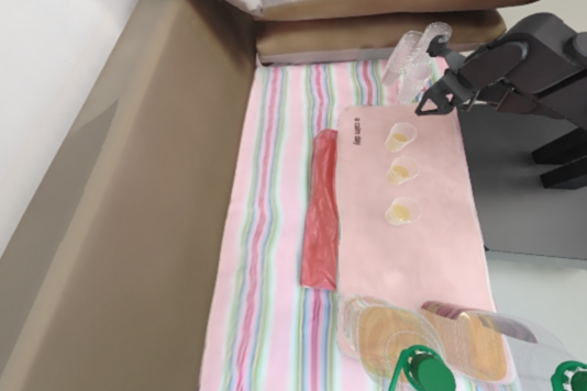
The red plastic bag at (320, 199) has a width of 0.09 m.
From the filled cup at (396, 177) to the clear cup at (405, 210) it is 0.09 m.
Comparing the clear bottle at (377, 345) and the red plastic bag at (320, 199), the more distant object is the red plastic bag.
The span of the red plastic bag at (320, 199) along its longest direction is 0.48 m.
